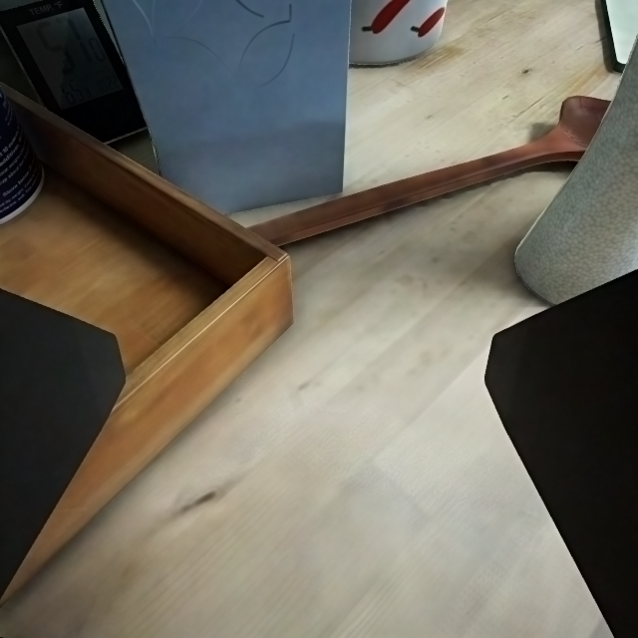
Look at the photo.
Prompt: farther from camera: the surface at (143, 588) or the wooden spoon at (566, 140)?
Response: the wooden spoon at (566, 140)

Prompt: I want to know how far the surface at (599, 498) is from the camera. A rough figure will do.
Response: about 7 cm

Prompt: Which is closer: the surface at (421, 86), the surface at (604, 449)?
Response: the surface at (604, 449)

